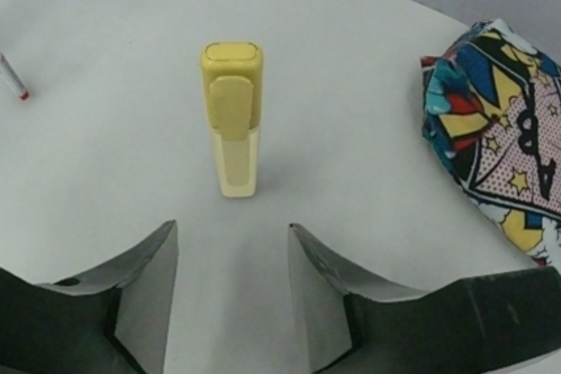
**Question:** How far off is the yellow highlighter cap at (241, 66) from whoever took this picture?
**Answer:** ~11.7 centimetres

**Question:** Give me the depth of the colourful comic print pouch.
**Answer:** ~20.9 centimetres

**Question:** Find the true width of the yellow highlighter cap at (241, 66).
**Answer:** ~2.3 centimetres

